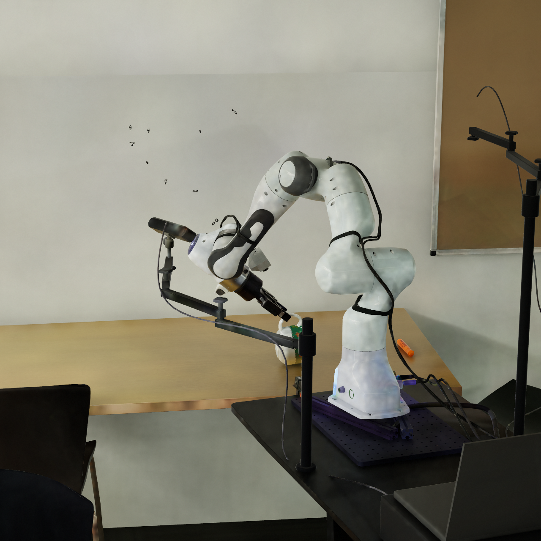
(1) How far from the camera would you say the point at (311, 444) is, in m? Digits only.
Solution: 3.44
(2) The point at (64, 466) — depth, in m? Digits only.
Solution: 3.96
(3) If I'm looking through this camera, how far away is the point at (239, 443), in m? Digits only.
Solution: 4.91
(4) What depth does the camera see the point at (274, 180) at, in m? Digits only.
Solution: 3.95
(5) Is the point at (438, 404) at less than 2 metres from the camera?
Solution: No.
